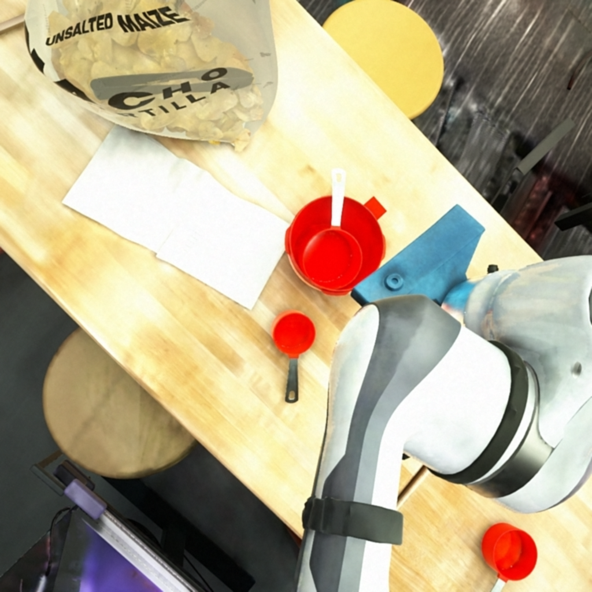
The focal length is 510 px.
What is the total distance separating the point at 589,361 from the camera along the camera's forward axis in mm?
291

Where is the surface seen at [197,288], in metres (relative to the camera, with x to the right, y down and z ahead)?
(-0.145, -0.011, 0.748)

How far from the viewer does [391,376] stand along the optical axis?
292 mm

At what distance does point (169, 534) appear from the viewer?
1.399m

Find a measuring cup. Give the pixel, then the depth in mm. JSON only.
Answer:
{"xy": [296, 341], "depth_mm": 760}

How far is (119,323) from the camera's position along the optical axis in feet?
2.371

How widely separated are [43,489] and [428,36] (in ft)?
5.458

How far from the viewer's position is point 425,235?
1.529 feet

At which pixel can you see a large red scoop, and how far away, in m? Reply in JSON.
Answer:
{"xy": [336, 253], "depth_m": 0.772}

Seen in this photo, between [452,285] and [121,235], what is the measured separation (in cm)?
48.2

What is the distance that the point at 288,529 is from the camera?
1.607m

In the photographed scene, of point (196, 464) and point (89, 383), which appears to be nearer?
point (89, 383)

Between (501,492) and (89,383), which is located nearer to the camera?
(501,492)

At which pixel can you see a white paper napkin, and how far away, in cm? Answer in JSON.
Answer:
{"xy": [113, 194], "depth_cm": 73.9}

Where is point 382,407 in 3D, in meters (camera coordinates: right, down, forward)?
(0.049, 0.063, 0.288)

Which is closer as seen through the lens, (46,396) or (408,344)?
(408,344)

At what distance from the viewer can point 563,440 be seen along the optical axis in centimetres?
30.5

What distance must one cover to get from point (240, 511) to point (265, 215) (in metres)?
1.198

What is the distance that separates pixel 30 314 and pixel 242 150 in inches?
45.00

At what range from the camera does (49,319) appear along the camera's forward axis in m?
1.606
